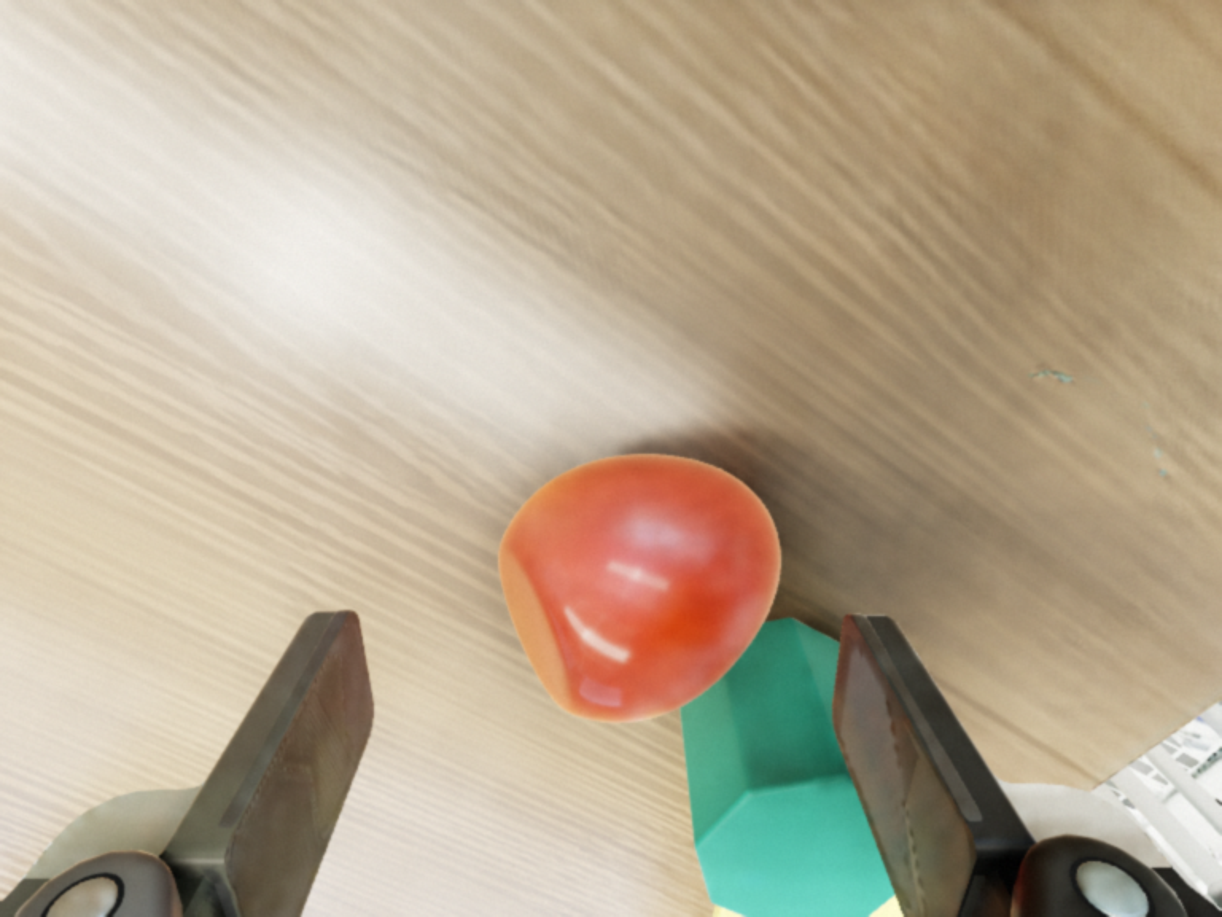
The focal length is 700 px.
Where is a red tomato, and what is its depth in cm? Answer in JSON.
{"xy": [645, 588], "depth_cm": 9.7}
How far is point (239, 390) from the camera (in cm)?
12.5
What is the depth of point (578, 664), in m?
0.099
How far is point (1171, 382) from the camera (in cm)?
12.4
